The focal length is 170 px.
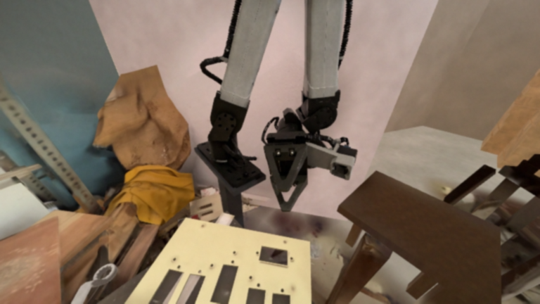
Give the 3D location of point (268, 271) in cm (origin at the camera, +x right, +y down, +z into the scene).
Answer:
(-0.2, 15.5, 21.9)

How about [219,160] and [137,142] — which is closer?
[219,160]

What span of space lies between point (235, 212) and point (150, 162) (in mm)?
430

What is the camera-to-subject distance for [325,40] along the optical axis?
263 millimetres

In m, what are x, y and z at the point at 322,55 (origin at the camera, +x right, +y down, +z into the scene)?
(0.086, -0.157, 0.275)

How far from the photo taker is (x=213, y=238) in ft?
0.830

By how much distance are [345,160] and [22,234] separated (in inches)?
26.69

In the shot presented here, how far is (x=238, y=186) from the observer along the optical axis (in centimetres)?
32.8

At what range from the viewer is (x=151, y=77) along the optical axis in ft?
2.122

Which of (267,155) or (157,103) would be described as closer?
(267,155)

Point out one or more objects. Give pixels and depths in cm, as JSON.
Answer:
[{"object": "yellow cloth", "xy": [156, 191], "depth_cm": 61.4}, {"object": "wooden board", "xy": [73, 228], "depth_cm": 38.2}, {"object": "small cream panel", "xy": [218, 203], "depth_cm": 86.3}, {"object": "brown crumpled cloth", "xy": [157, 138], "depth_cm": 68.6}]

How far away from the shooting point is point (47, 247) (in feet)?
1.119

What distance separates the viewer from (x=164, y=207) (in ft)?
2.094

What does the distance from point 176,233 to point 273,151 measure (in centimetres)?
19.5

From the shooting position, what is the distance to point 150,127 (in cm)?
68.3

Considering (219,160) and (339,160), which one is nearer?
(339,160)

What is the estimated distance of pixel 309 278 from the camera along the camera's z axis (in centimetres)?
21.4

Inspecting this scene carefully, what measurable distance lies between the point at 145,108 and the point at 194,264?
0.667 meters
